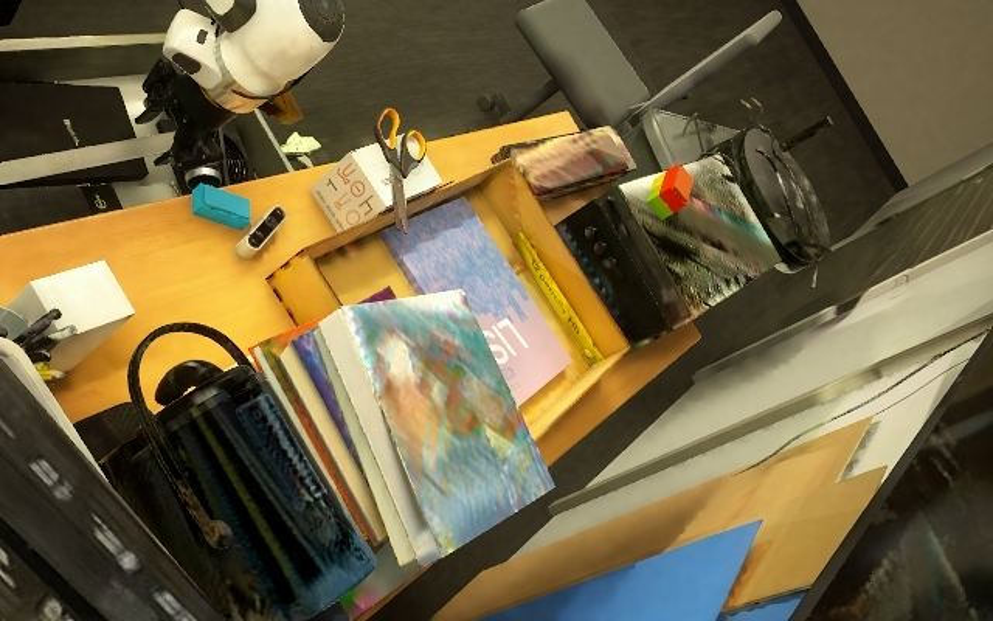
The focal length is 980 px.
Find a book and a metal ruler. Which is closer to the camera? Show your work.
Book: at (382, 353), depth ≈ 86.9 cm
Metal ruler: at (22, 169), depth ≈ 111.3 cm
Compare the depths: 86.9 < 111.3
Answer: book
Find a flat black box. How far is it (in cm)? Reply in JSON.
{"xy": [58, 118], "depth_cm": 117.1}
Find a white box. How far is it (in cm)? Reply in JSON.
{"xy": [79, 306], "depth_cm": 80.7}
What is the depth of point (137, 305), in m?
1.00
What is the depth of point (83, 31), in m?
2.38
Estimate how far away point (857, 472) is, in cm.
171.0
